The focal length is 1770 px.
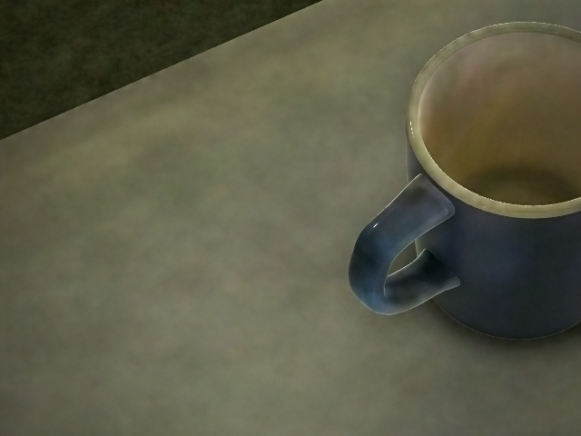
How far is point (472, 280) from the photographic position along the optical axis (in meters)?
0.451

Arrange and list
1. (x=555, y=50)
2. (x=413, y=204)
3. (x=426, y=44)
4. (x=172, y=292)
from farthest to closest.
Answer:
1. (x=426, y=44)
2. (x=172, y=292)
3. (x=555, y=50)
4. (x=413, y=204)

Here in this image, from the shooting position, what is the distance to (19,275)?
0.497 meters

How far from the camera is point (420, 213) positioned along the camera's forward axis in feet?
1.400

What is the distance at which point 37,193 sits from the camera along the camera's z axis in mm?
512

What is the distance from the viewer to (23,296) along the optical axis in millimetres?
493

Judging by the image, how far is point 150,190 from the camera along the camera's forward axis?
20.11 inches

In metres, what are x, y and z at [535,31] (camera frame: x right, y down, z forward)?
(0.062, -0.048, 0.451)

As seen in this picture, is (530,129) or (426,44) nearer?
(530,129)

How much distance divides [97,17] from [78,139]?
62.7 centimetres

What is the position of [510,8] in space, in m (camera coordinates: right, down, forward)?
(0.067, -0.064, 0.542)

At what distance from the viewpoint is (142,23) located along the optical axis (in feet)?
3.717

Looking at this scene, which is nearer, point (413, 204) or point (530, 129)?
point (413, 204)

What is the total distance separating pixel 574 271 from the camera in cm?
44.4

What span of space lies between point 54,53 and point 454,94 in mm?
691

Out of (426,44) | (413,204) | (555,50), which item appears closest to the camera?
(413,204)

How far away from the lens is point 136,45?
112.3 cm

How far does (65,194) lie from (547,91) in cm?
14.2

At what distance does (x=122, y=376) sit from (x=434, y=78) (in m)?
0.117

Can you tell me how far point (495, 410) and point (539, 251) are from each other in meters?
0.054

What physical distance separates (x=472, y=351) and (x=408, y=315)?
0.021 m

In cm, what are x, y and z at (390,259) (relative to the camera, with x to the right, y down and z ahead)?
(2.4, 1.0, 42.6)

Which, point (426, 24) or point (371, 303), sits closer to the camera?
point (371, 303)
